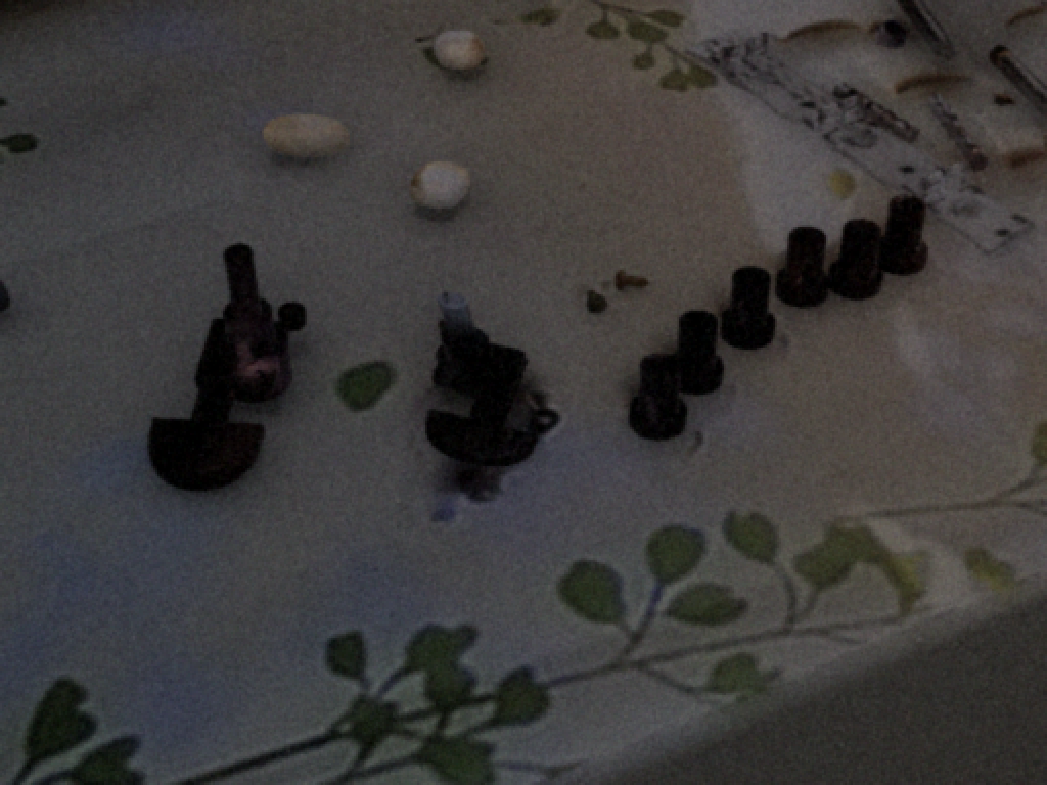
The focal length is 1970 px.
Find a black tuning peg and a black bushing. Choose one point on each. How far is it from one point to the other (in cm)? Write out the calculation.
Black tuning peg: at (221, 458), depth ≈ 36.5 cm
Black bushing: at (863, 270), depth ≈ 40.6 cm
Offset across the image ≈ 13.2 cm
Depth offset = 40.6 - 36.5 = 4.1 cm
Total distance = √(offset across the image² + depth offset²) = √(13.2² + 4.1²) = 13.8 cm
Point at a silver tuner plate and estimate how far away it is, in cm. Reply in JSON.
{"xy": [931, 187], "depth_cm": 43.2}
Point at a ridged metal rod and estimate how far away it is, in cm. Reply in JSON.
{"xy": [962, 142], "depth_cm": 44.7}
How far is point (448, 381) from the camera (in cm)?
37.9
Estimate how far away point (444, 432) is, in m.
0.38
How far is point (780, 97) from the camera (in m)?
0.47
